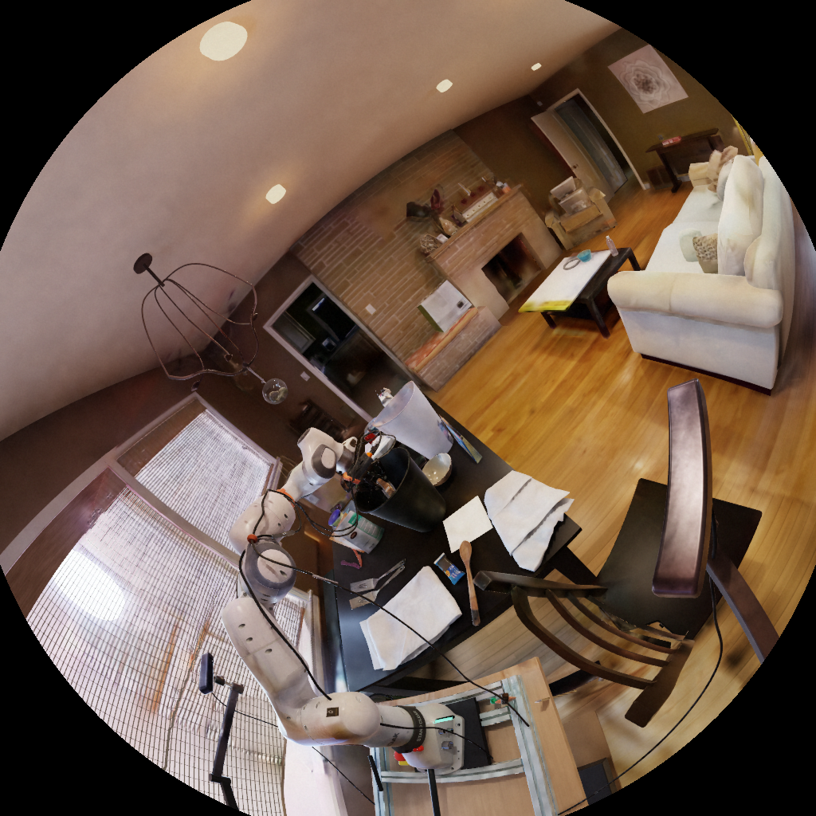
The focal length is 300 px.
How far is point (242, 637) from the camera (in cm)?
36.6
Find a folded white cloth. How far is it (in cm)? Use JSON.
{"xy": [519, 529], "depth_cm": 77.5}
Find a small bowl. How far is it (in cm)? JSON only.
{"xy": [436, 465], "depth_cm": 129.8}
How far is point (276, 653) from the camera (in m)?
0.369
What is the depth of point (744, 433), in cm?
81.1
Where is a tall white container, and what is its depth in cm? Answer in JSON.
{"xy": [418, 417], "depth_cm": 123.8}
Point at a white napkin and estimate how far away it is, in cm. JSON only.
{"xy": [470, 513], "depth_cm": 99.7}
